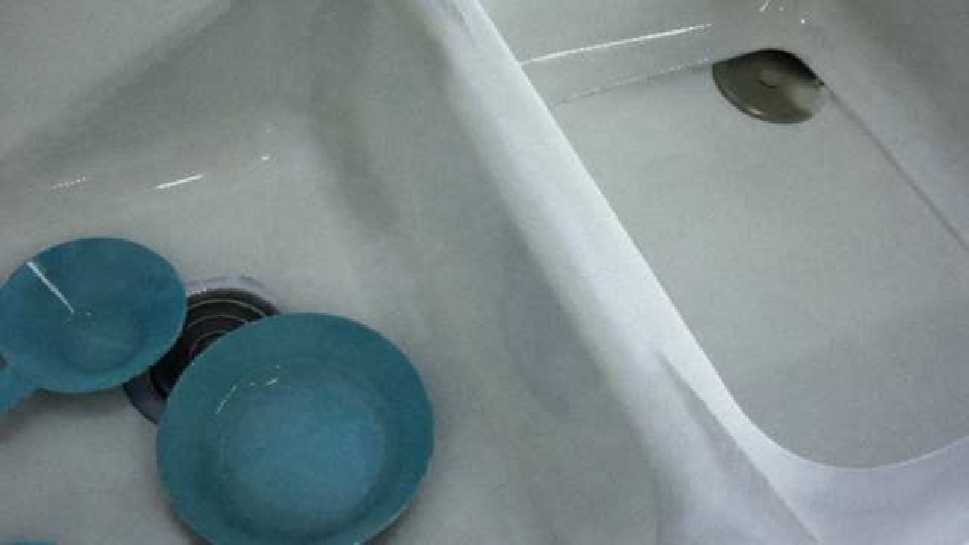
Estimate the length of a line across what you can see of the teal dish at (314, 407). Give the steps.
Actual span ≈ 14.6 cm
Opposite edges: (157, 428), (434, 428)
Apparent span = 434 - 157 = 277 px
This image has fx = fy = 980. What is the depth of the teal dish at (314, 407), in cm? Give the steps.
Depth = focal length · actual span / apparent span = 980 · 14.6 / 277 = 51.7 cm
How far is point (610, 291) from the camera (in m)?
0.44
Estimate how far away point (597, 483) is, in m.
0.45
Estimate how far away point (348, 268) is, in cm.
61.8
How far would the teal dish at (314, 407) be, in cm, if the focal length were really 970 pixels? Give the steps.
Depth = focal length · actual span / apparent span = 970 · 14.6 / 277 = 51.1 cm
